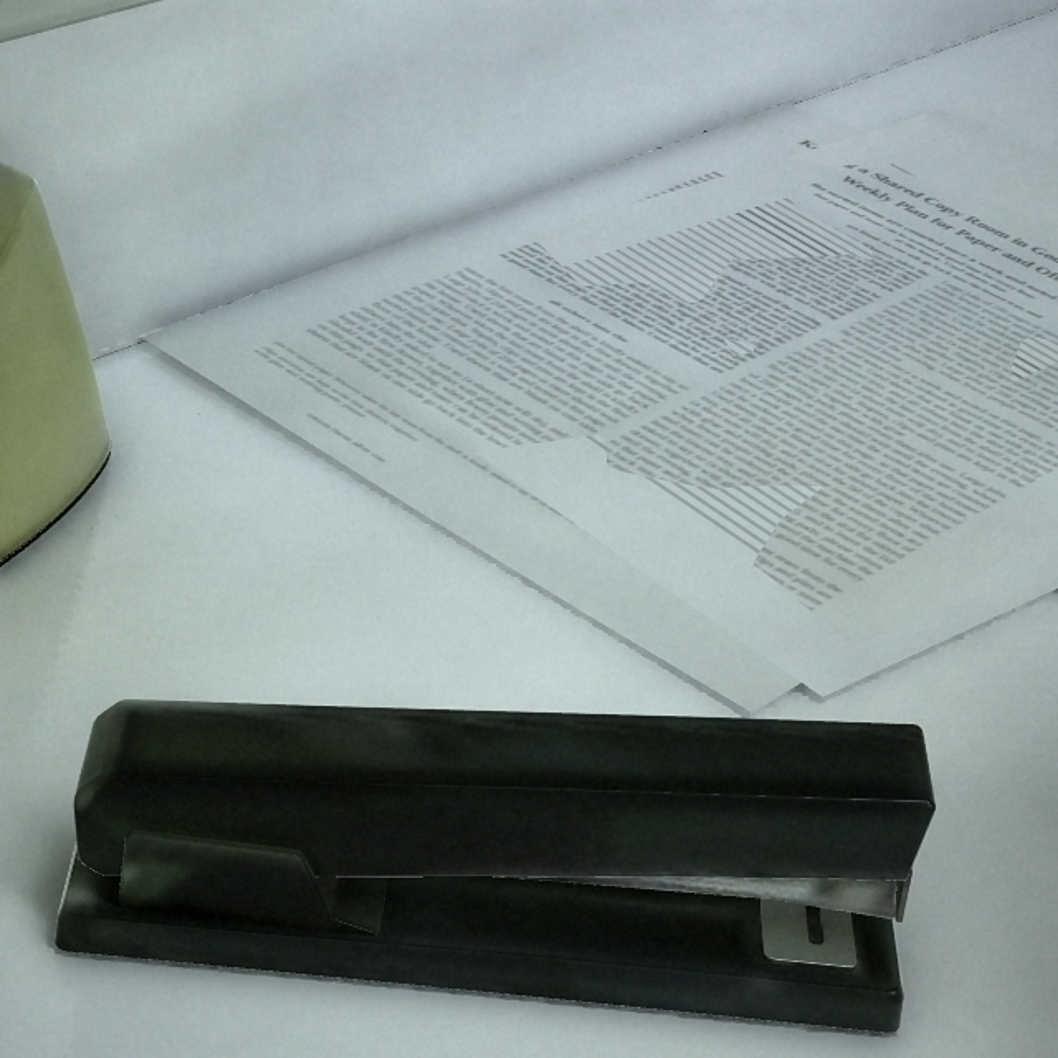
Is the black stapler's width under 0.03 metres?
[A] No
[B] Yes
Answer: A
How long is the black stapler physically?
[A] 0.08 metres
[B] 0.16 metres
Answer: B
